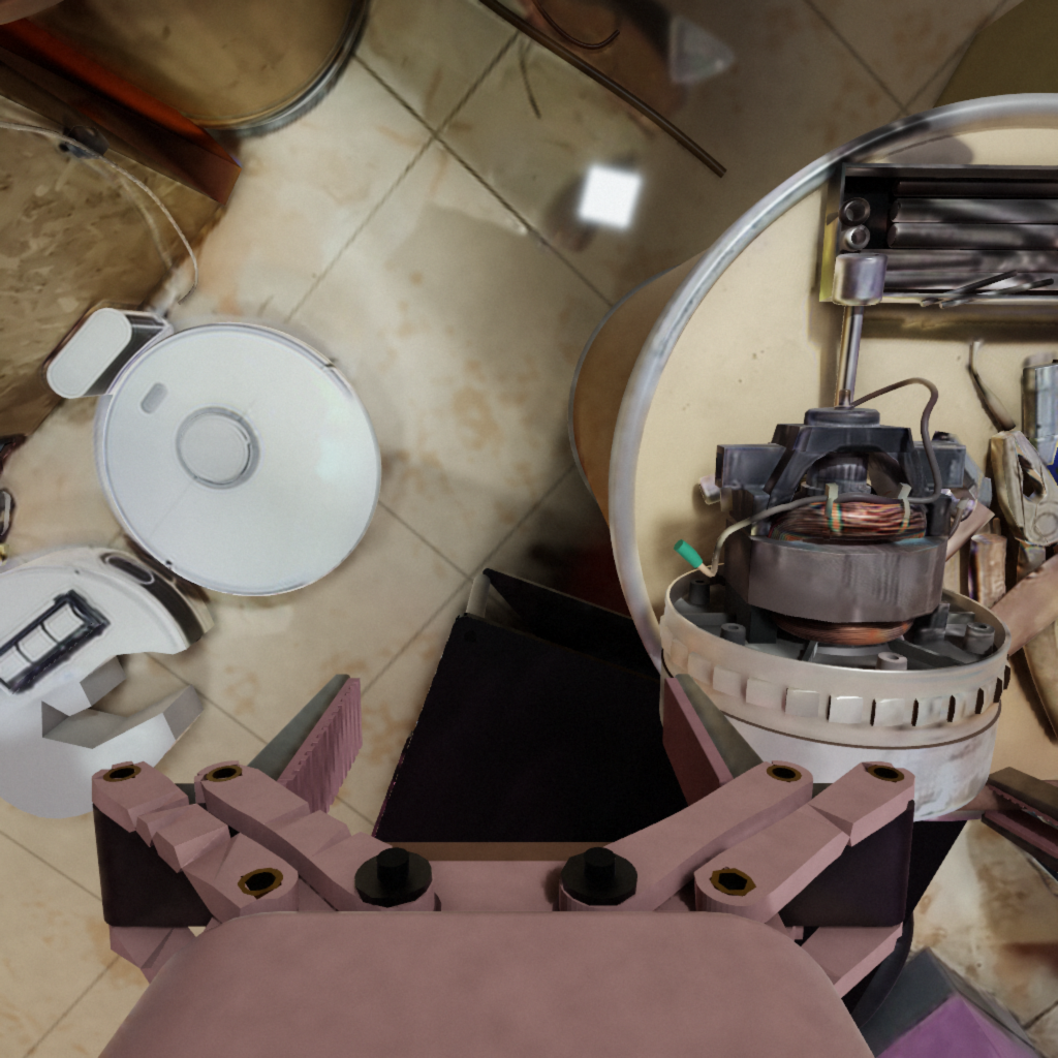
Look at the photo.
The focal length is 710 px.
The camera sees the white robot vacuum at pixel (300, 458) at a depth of 88.7 cm.
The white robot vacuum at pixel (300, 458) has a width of 34.7 cm.
